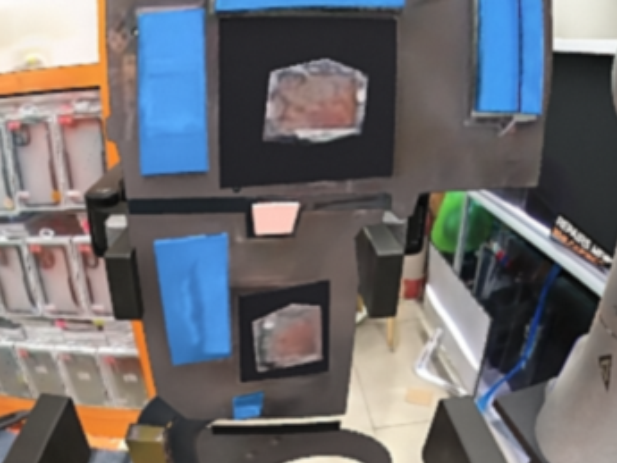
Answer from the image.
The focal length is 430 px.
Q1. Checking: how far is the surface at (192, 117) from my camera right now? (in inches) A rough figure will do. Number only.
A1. 4

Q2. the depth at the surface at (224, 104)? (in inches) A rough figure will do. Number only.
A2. 4

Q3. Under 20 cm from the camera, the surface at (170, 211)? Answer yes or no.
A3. yes

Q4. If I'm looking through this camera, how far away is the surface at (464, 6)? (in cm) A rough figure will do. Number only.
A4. 10

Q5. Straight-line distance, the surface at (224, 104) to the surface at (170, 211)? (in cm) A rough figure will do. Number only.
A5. 3

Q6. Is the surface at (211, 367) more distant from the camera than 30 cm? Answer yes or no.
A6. no

